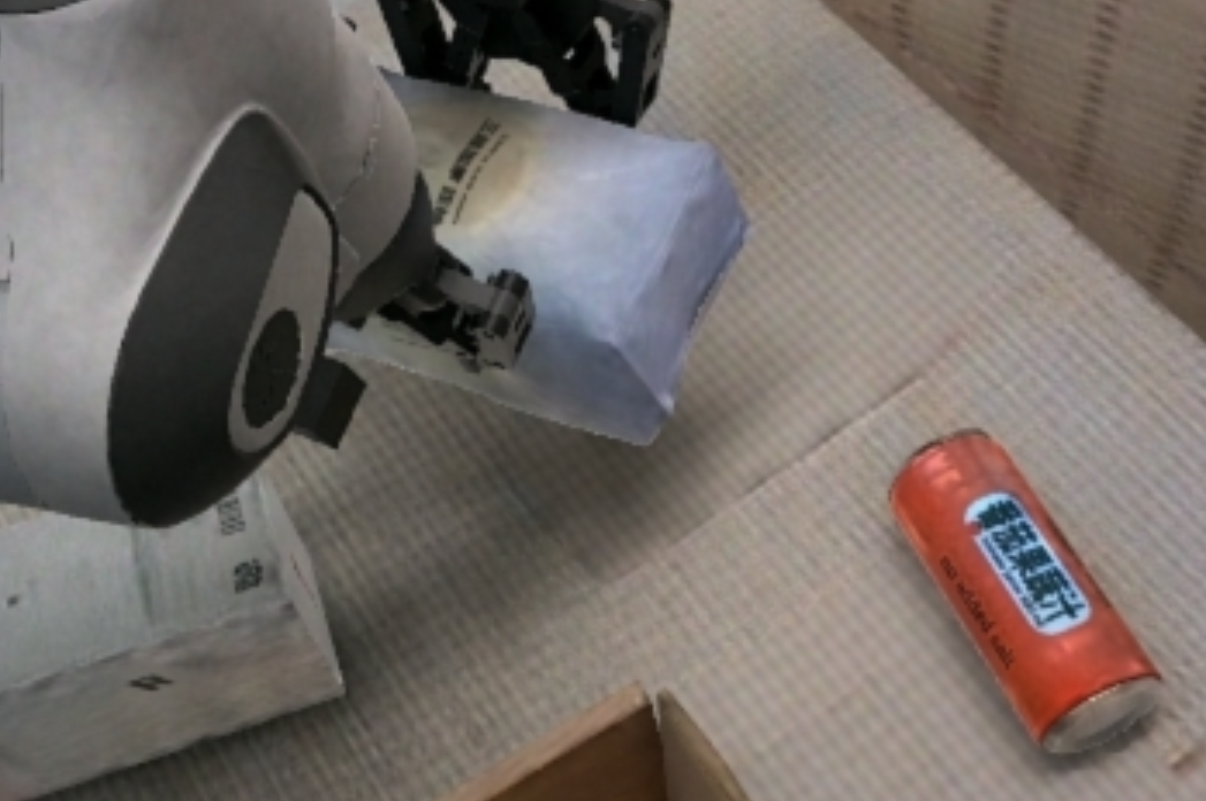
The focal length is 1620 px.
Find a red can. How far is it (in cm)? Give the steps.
Position in the image: (1007, 550)
Opposite edges: (918, 449), (1117, 735)
Span in the image = √((1117 - 918)² + (735 - 449)²) = 348 px
Actual span ≈ 15.2 cm
Distance from the camera = focal length · actual span / span in the image = 1620 · 15.2 / 348 = 70.8 cm
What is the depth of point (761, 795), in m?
0.723
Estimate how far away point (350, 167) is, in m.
0.485
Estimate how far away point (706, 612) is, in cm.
77.6
